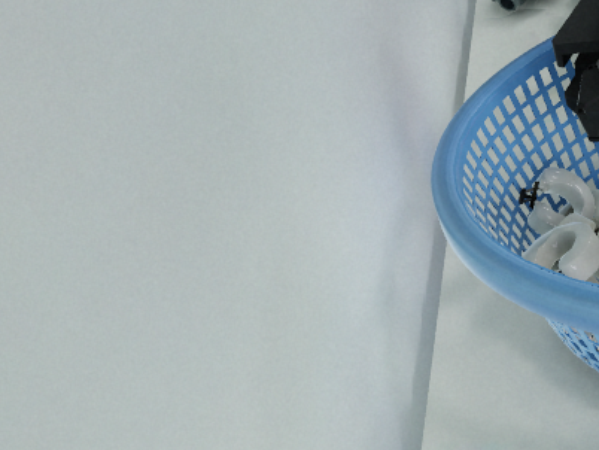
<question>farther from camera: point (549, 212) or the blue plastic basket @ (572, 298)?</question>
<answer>Point (549, 212).</answer>
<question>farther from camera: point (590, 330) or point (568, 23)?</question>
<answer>Point (568, 23).</answer>
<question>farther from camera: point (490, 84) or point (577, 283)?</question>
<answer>Point (490, 84).</answer>
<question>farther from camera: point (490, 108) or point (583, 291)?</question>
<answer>Point (490, 108).</answer>
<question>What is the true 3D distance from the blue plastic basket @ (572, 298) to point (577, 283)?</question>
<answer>Around 0.008 meters.</answer>
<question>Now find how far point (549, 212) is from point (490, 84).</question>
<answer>Around 0.081 meters.</answer>
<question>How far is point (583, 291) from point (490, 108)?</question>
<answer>Around 0.175 meters.</answer>
